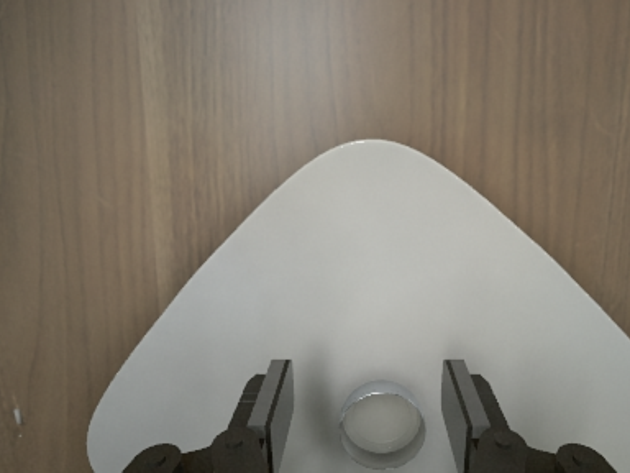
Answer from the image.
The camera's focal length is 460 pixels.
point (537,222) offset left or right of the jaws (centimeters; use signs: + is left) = -7.6
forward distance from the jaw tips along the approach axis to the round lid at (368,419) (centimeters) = 4.0
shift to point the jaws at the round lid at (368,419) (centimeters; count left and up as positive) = [-0.1, -4.6]
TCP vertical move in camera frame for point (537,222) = up
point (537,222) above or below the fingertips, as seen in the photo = above
